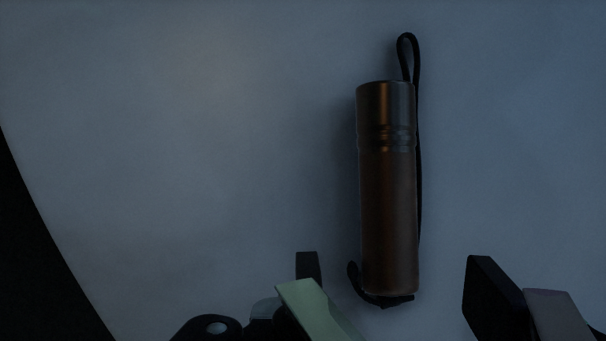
**Which is the more faraway one, the spot at pixel (x=150, y=78) or the spot at pixel (x=216, y=320)?**
Of the spot at pixel (x=150, y=78) and the spot at pixel (x=216, y=320), the camera is farther from the spot at pixel (x=150, y=78).

**i need the depth for the flashlight seen at (x=391, y=257)**
From the viewpoint of this photo, the flashlight seen at (x=391, y=257) is 20.9 centimetres away.

**Camera-to-spot at pixel (x=70, y=85) range?**
Looking through the camera, the spot at pixel (x=70, y=85) is about 24.5 centimetres away.

**Which one's further back, the spot at pixel (x=521, y=283) or the spot at pixel (x=479, y=316)?**
Comparing the spot at pixel (x=479, y=316) and the spot at pixel (x=521, y=283), the more distant object is the spot at pixel (x=521, y=283).

**Is the separation between the spot at pixel (x=594, y=40) and the camera under 12 centimetres? True or false?**
False

**How far is the spot at pixel (x=266, y=222) from where the picture was taken?**
Seen from the camera, the spot at pixel (x=266, y=222) lies at a depth of 23.7 centimetres.

